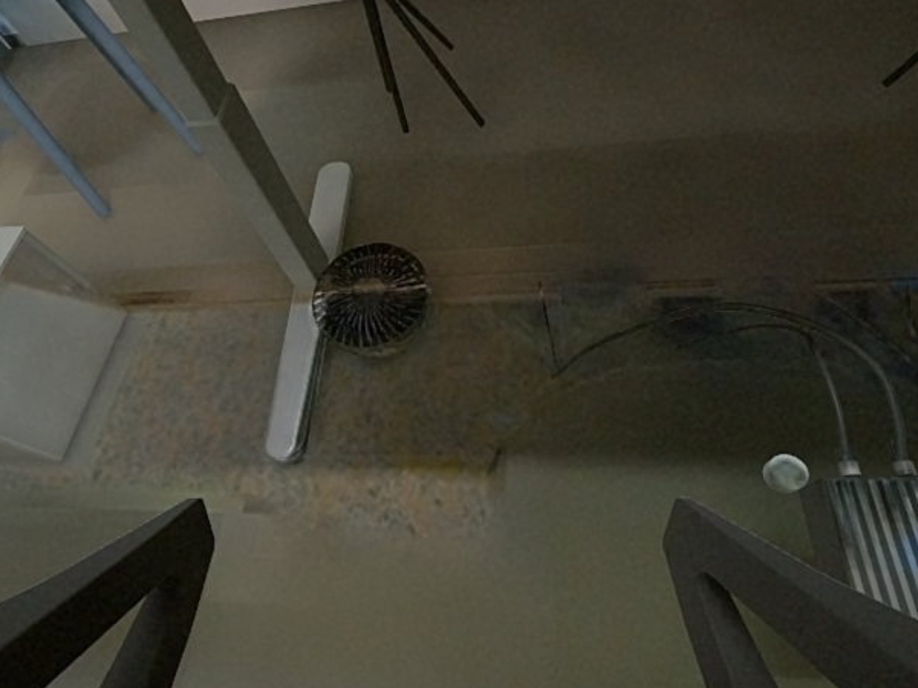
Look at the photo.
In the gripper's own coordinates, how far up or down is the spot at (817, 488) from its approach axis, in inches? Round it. 7 inches down
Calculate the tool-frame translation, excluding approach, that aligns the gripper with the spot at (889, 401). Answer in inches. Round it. 13 inches to the right and 5 inches down
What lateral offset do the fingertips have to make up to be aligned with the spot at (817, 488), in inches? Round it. 11 inches to the right
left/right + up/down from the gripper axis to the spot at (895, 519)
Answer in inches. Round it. 12 inches to the right and 7 inches down
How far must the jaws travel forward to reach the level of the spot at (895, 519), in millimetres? ~171 millimetres
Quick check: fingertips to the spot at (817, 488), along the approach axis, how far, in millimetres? ~205 millimetres
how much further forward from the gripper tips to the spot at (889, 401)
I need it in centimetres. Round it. ~24 centimetres
